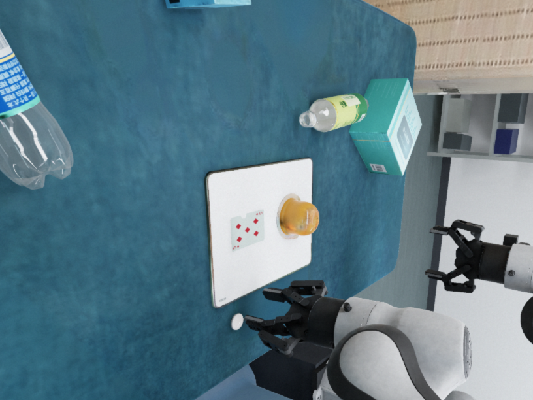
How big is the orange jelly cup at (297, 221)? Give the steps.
Real size ≈ 8.4 cm
Edge pixels: (297, 195), (297, 237)
Apparent size = 237 − 195 = 42 px
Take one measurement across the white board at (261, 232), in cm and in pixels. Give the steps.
Real size ≈ 22.4 cm
Edge pixels: (258, 164), (265, 286)
Apparent size = √((265 − 258)² + (286 − 164)²) = 122 px
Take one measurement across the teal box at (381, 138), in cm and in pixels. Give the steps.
Real size ≈ 23.2 cm
Edge pixels: (369, 172), (403, 78)
Apparent size = √((403 − 369)² + (172 − 78)²) = 100 px
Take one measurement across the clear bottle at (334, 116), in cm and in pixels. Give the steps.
Real size ≈ 5.9 cm
Edge pixels: (329, 97), (338, 128)
Apparent size = √((338 − 329)² + (128 − 97)²) = 32 px
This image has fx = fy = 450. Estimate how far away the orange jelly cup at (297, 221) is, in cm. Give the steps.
Distance from the camera = focal length × real size ÷ apparent size = 450 × 8.4 ÷ 42 = 90.0 cm
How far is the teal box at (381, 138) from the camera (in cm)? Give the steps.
Distance from the camera = focal length × real size ÷ apparent size = 450 × 23.2 ÷ 100 = 104.4 cm
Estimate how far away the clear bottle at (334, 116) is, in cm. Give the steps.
Distance from the camera = focal length × real size ÷ apparent size = 450 × 5.9 ÷ 32 = 83.0 cm
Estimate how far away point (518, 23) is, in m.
1.199
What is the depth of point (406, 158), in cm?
110.5
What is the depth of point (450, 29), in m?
1.284
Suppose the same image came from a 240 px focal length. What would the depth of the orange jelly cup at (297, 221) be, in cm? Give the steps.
Distance from the camera = focal length × real size ÷ apparent size = 240 × 8.4 ÷ 42 = 48.0 cm
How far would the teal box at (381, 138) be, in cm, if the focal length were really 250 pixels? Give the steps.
Distance from the camera = focal length × real size ÷ apparent size = 250 × 23.2 ÷ 100 = 58.0 cm
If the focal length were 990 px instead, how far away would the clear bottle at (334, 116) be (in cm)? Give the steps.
Distance from the camera = focal length × real size ÷ apparent size = 990 × 5.9 ÷ 32 = 182.5 cm
